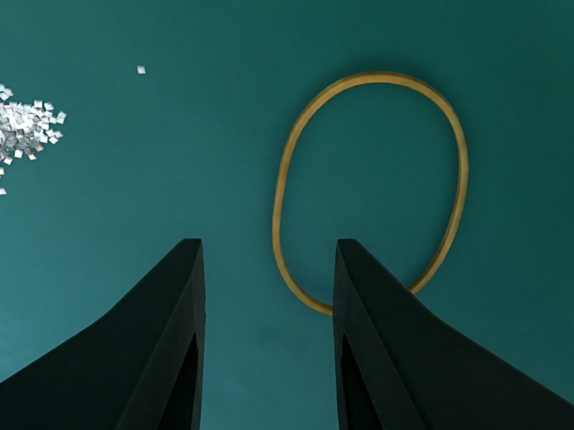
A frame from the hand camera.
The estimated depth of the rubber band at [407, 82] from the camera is 12.4 centimetres.
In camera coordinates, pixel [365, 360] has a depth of 8.8 centimetres.
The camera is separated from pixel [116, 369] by 7.0 centimetres.
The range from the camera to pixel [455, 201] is 14.0 centimetres.
